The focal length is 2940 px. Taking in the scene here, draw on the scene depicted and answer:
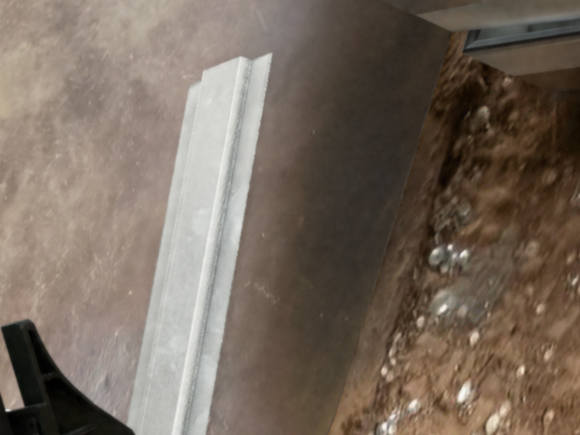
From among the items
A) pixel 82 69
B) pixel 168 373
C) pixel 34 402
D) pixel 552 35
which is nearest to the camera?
pixel 552 35

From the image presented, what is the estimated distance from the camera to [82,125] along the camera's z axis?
2.115 m

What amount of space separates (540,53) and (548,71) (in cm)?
4.9

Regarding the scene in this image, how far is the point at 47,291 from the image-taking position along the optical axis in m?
2.058

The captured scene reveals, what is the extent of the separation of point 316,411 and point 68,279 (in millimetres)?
323

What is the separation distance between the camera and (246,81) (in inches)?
77.85

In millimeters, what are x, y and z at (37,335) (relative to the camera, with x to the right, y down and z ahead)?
(-150, 70, 1746)

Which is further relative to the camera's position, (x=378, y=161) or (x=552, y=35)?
(x=378, y=161)

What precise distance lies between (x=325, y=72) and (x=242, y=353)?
198mm

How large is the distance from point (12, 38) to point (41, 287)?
259 mm

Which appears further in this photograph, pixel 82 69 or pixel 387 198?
pixel 82 69

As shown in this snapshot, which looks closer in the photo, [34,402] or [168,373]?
[34,402]

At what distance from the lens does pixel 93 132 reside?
6.887 feet

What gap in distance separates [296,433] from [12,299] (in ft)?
1.218

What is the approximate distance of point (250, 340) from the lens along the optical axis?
185.9cm

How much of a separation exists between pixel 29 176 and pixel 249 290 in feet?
1.037

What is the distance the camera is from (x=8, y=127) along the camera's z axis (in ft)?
7.186

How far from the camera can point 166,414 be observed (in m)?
1.877

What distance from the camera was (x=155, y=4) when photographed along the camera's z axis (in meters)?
2.109

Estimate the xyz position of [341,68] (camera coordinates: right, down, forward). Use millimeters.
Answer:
(33, -97, 1907)

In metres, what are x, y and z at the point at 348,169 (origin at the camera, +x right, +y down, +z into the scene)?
(0.037, -0.030, 1.857)

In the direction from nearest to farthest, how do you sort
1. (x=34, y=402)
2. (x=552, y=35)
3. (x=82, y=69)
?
(x=552, y=35) < (x=34, y=402) < (x=82, y=69)

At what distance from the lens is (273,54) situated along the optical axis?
1.972 m
